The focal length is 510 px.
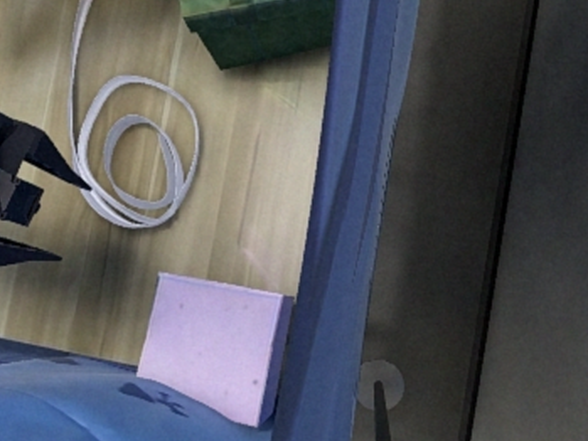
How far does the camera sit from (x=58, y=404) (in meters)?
0.324

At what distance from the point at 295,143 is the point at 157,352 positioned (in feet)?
0.845

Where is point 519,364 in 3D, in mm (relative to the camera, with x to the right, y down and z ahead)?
(377, 244, 843)

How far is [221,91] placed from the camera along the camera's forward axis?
58.0 cm

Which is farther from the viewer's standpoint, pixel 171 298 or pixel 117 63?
pixel 117 63

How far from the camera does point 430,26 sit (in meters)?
1.337

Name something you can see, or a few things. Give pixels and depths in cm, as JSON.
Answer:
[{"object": "pink box", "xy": [245, 350], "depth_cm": 45.9}, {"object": "green gift box", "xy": [273, 36], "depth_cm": 53.3}]

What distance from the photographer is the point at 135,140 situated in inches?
23.05

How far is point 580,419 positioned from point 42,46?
767mm

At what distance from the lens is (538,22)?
1.195 meters

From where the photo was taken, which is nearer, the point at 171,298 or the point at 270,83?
the point at 171,298

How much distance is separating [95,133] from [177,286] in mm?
231

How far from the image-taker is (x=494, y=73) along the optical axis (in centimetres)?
129.2

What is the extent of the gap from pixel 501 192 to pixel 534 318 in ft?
1.457

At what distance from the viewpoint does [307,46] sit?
0.563m

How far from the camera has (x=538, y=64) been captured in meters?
1.119

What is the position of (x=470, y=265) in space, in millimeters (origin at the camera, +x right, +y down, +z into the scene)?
(420, 112, 1218)
